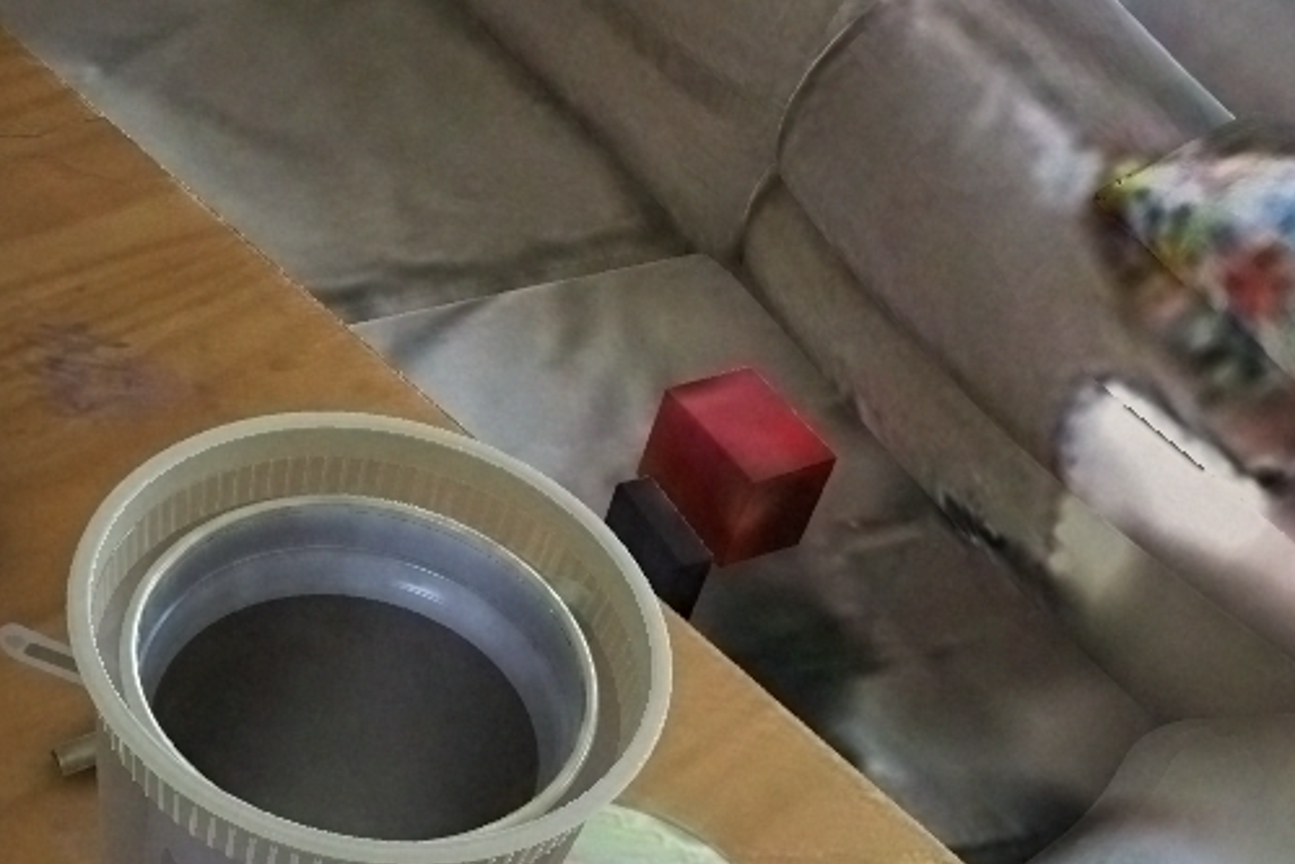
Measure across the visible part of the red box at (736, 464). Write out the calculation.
Actual size ~ 16.9 cm
Edge pixels: (667, 386), (801, 538)
Apparent size = sqrt((801 - 667)**2 + (538 - 386)**2) = 203 px
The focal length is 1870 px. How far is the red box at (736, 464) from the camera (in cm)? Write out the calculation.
Distance = focal length * actual size / apparent size = 1870 * 16.9 / 203 = 155.7 cm
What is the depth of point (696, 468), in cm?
147.9
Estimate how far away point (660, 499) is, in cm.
134.8
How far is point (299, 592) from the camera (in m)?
0.411
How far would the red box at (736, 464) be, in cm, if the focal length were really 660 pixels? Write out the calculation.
Distance = focal length * actual size / apparent size = 660 * 16.9 / 203 = 54.9 cm
